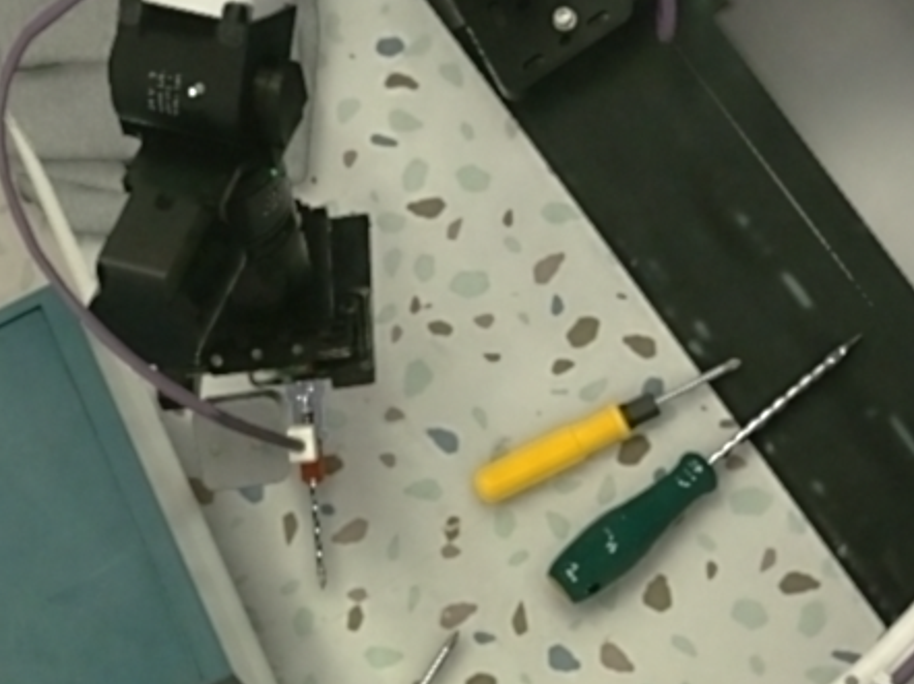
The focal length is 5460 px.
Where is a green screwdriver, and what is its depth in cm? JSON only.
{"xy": [592, 577], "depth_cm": 267.9}
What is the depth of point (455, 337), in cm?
277.9
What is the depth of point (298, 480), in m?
2.774
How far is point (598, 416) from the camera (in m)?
2.722
